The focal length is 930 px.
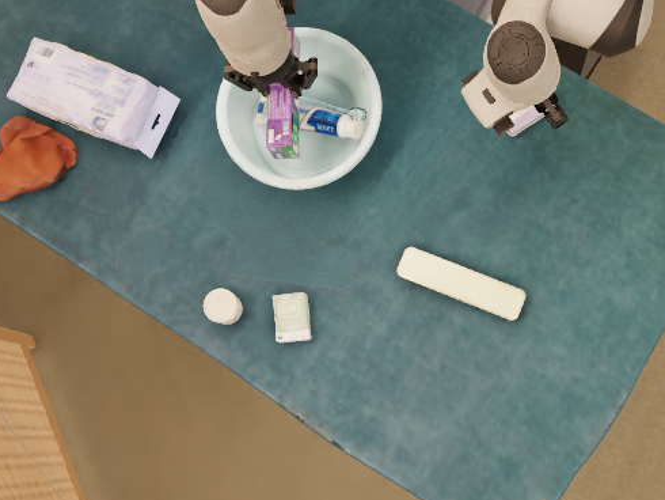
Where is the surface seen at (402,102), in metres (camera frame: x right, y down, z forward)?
(0.114, -0.238, 1.513)

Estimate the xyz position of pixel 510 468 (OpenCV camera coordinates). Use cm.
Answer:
(27.0, 32.9, 137.3)

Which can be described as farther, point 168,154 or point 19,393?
point 19,393

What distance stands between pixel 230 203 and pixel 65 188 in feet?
0.917

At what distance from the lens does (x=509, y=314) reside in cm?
139.7

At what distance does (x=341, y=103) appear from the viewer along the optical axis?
4.996ft

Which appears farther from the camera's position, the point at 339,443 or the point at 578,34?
the point at 339,443

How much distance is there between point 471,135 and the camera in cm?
148.5

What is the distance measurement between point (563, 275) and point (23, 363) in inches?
54.79

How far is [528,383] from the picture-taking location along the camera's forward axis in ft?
4.575

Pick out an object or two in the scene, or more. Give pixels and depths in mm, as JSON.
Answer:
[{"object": "light purple tissue pack", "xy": [107, 88], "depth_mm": 1512}, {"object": "orange-brown cloth", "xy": [22, 170], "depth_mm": 1554}]

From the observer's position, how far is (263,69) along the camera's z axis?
120.8 centimetres

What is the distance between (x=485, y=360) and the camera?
1.411 metres

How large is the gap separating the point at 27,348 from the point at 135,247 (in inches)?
36.05

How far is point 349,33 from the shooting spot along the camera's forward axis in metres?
1.550

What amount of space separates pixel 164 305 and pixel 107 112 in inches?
12.51

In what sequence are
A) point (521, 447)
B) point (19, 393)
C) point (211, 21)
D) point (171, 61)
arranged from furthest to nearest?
point (19, 393) → point (171, 61) → point (521, 447) → point (211, 21)

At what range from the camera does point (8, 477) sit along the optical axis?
6.301 ft
